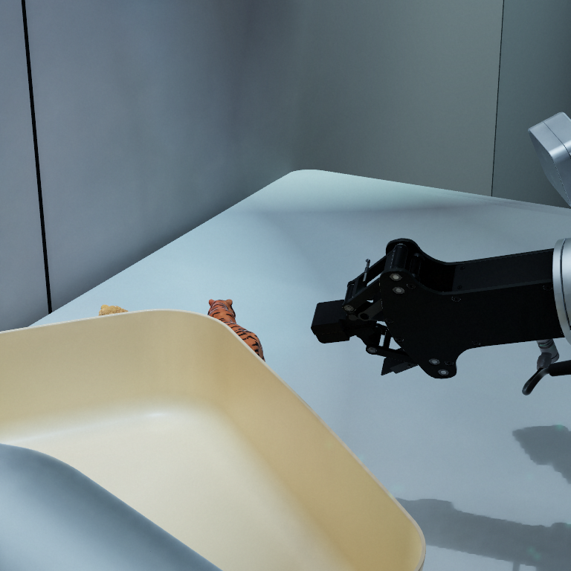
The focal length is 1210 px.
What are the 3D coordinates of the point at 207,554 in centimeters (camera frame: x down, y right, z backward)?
(15.7, -4.6, -70.5)

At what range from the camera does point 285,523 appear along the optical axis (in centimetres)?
73.0

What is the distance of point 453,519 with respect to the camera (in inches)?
29.26

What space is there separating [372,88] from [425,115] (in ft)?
0.691

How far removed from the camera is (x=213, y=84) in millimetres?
1215

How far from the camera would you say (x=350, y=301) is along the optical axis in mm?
667

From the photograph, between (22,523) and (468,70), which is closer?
(22,523)

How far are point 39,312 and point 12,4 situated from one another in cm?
25.8

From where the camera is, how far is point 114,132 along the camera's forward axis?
3.534 feet

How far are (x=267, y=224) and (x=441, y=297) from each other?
0.606m

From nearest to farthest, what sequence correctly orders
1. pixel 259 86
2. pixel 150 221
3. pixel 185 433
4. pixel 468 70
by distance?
pixel 185 433 → pixel 150 221 → pixel 259 86 → pixel 468 70

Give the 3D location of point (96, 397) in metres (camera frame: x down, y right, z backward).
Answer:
(0.077, -0.131, -0.838)

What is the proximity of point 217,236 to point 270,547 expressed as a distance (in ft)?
1.755

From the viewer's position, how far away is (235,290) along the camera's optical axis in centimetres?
107.5

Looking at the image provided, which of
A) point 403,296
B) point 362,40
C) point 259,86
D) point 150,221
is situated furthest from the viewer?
point 362,40

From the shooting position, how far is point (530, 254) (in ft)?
2.094

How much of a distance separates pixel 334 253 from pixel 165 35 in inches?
10.19

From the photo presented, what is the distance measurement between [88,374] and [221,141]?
1.546ft

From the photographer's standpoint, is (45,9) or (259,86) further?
(259,86)

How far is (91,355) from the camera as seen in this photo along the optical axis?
2.719 feet

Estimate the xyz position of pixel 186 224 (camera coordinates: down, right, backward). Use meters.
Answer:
(-0.061, -0.099, -1.216)

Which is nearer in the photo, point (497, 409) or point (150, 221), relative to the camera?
point (497, 409)

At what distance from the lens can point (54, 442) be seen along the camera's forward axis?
0.820m
